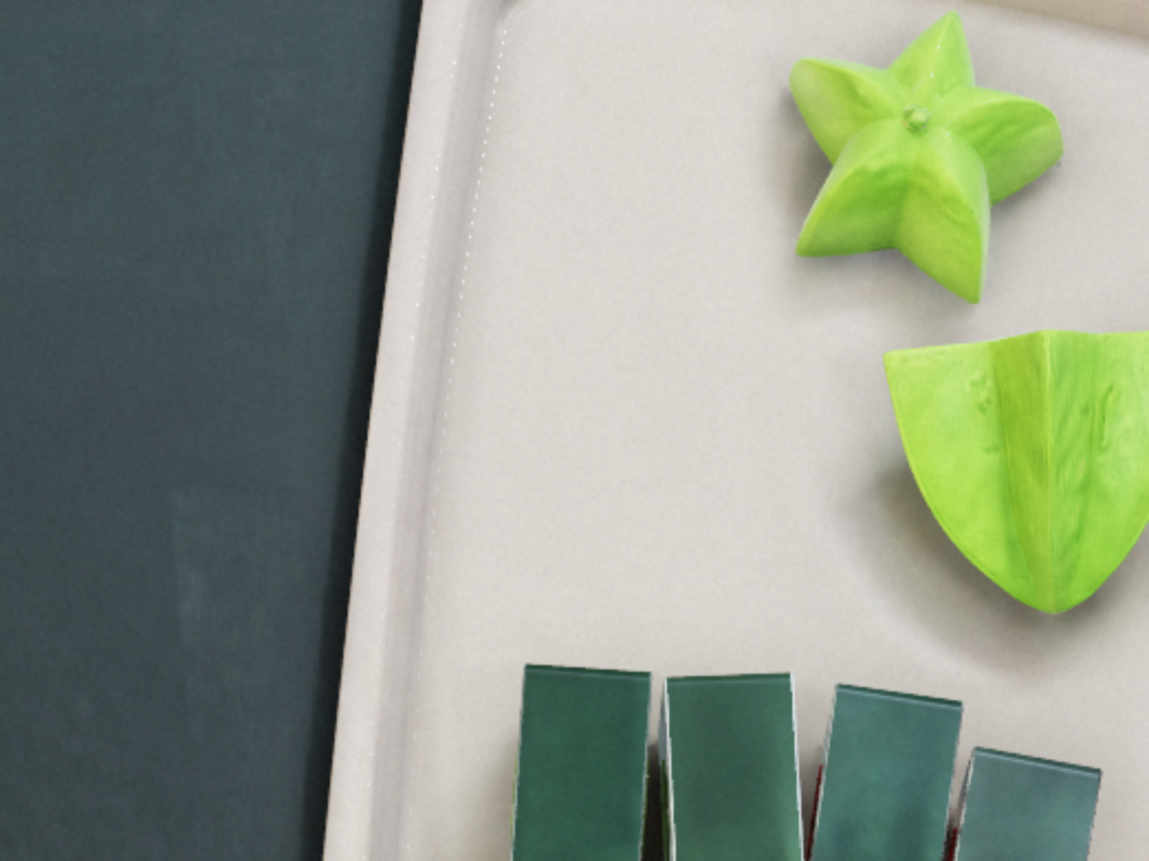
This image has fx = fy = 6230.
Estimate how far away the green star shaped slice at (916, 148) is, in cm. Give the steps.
True span ≈ 4.3 cm
Opposite edges: (889, 248), (955, 9)
Span in pixels = sqrt((955 - 889)^2 + (248 - 9)^2) = 248 px
Distance = focal length * true span / span in pixels = 6230 * 4.3 / 248 = 108.0 cm
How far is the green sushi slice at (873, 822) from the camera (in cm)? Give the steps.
True span ≈ 2.2 cm
Opposite edges: (812, 814), (946, 833)
Span in pixels = sqrt((946 - 812)^2 + (833 - 814)^2) = 135 px
Distance = focal length * true span / span in pixels = 6230 * 2.2 / 135 = 101.5 cm
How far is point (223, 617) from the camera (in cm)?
106.4
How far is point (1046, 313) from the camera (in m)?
1.072
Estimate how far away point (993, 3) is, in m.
1.086
